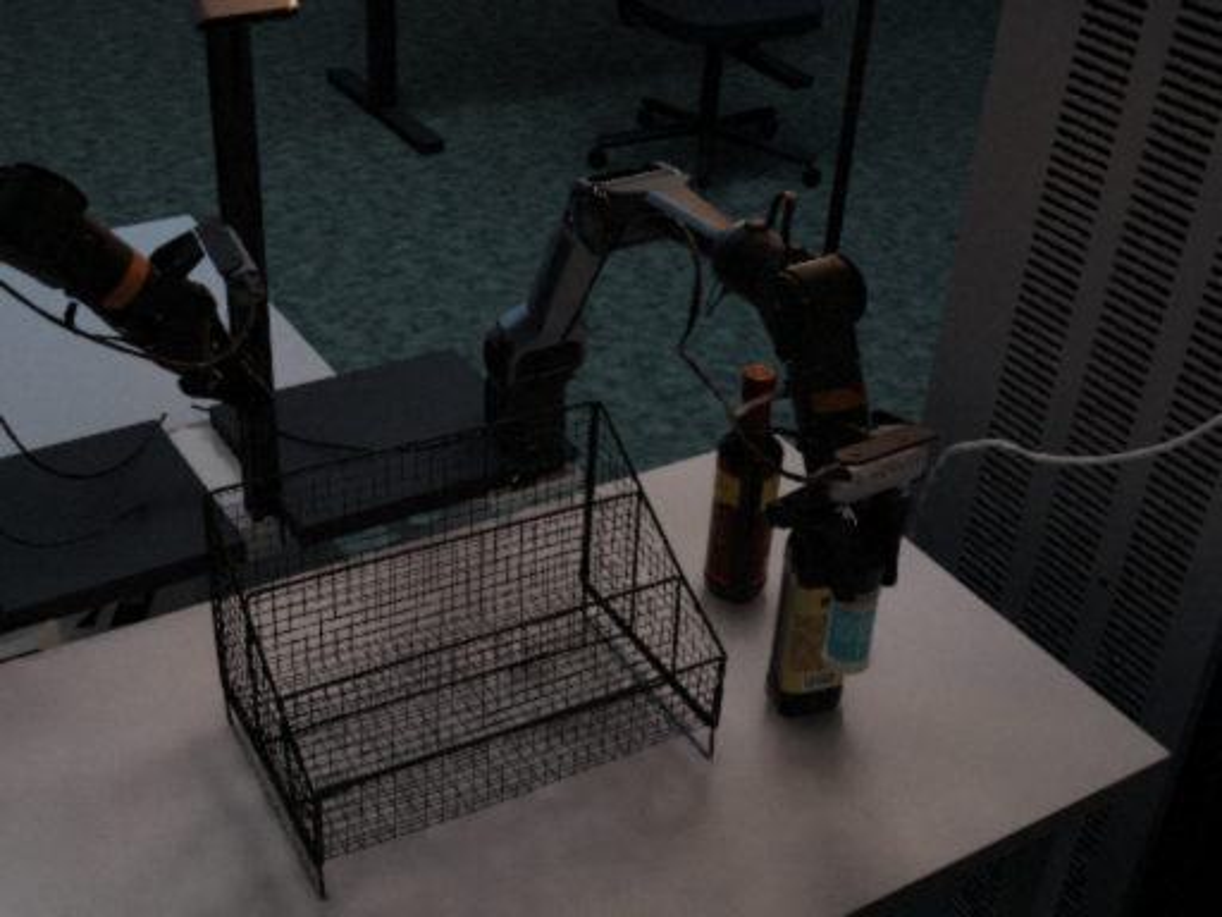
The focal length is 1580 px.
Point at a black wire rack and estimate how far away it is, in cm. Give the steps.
Location: (297, 846)
Opposite edges: (226, 711), (670, 547)
Apparent size = sqrt((670 - 226)**2 + (711 - 547)**2) = 473 px
True size ~ 39.5 cm
Depth = focal length * true size / apparent size = 1580 * 39.5 / 473 = 131.9 cm
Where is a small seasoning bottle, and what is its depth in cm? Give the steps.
Location: (853, 624)
Opposite edges: (843, 672), (866, 547)
Apparent size = sqrt((866 - 843)**2 + (672 - 547)**2) = 127 px
True size ~ 10.5 cm
Depth = focal length * true size / apparent size = 1580 * 10.5 / 127 = 130.6 cm
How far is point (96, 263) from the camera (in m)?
1.162
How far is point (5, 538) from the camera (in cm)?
150.2
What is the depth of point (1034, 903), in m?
1.495
